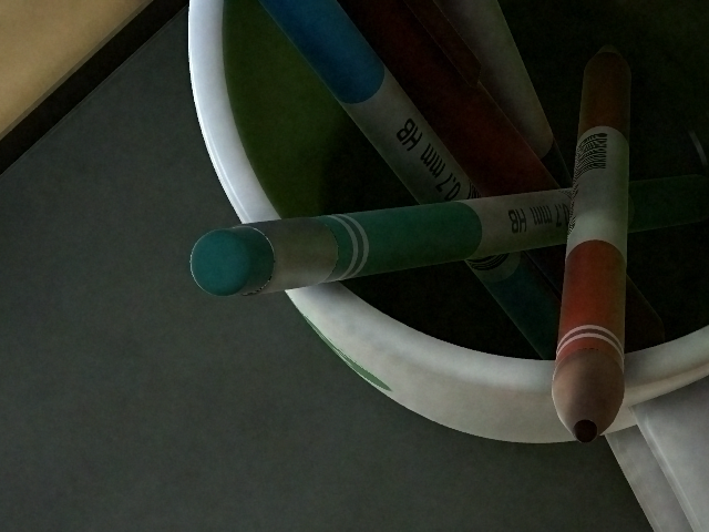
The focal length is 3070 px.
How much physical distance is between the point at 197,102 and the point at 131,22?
0.165 m

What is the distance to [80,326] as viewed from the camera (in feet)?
1.649

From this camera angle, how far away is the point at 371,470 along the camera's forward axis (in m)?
0.498

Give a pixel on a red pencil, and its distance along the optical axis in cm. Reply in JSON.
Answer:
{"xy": [588, 261], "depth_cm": 36.1}

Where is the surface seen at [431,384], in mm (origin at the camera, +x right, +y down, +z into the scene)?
(9, 14, 363)

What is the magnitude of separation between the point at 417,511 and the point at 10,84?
0.344 ft

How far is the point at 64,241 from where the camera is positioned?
0.505 meters

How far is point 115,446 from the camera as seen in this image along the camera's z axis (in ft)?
1.639

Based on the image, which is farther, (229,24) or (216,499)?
(216,499)

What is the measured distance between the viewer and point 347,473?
0.498 m

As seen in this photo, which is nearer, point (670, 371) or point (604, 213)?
point (670, 371)

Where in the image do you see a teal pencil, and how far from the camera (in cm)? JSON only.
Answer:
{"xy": [358, 248], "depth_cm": 34.4}

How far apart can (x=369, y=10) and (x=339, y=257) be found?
0.049 m

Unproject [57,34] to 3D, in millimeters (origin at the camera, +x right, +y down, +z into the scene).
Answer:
(-51, -40, 531)

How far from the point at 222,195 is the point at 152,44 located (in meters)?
0.028

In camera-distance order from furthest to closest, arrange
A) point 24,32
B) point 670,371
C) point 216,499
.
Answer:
point 24,32
point 216,499
point 670,371

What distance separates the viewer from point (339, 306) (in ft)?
1.143

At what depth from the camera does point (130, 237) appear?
504 millimetres

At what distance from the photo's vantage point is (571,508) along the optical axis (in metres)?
0.495
